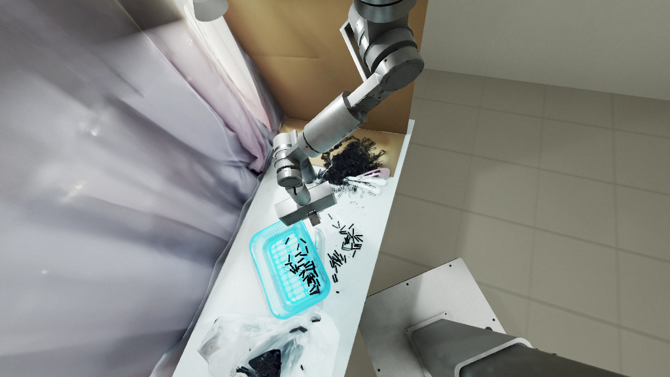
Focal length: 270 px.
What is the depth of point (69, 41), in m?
0.414
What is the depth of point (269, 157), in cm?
110.4
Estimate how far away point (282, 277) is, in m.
0.897
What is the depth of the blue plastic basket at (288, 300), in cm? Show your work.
Actual size: about 29.2 cm
Opposite edges: (268, 226), (306, 309)
Size in the image = sqrt((306 - 268)^2 + (309 - 226)^2) = 91 px
Distance = focal length * actual size / size in the image = 270 * 29.2 / 91 = 86.6 cm
